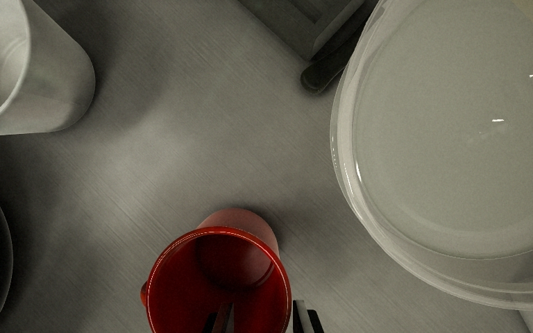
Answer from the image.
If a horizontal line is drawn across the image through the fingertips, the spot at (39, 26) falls above it.
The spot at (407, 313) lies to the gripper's right.
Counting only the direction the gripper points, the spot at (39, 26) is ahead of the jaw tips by 1.1 centimetres.
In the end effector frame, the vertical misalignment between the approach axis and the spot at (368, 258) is 0.8 centimetres up.
